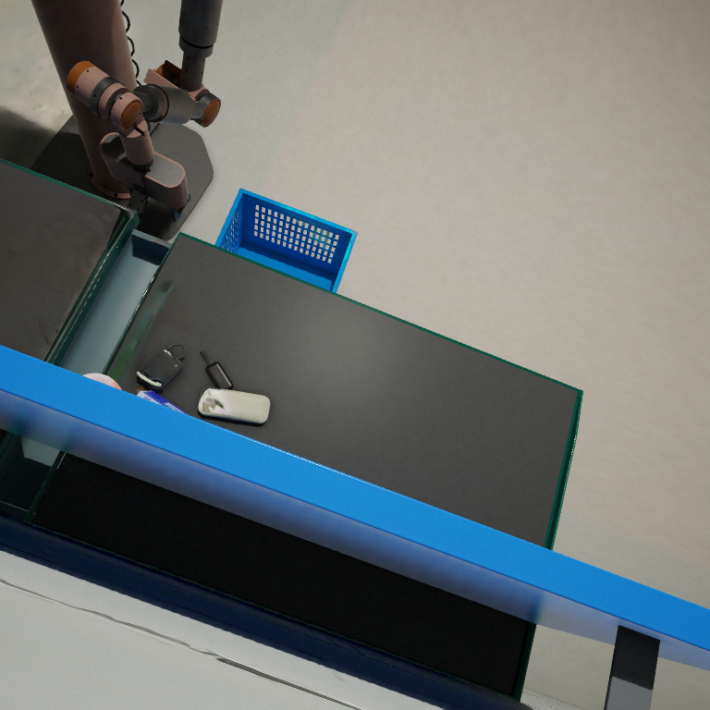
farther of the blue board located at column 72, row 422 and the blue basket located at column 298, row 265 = blue basket
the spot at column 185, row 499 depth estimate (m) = 0.86
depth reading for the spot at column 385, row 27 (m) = 2.33
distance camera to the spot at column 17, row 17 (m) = 2.07
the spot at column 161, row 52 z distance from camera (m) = 2.13
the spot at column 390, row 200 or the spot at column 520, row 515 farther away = spot at column 390, row 200
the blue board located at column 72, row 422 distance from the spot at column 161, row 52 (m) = 2.09
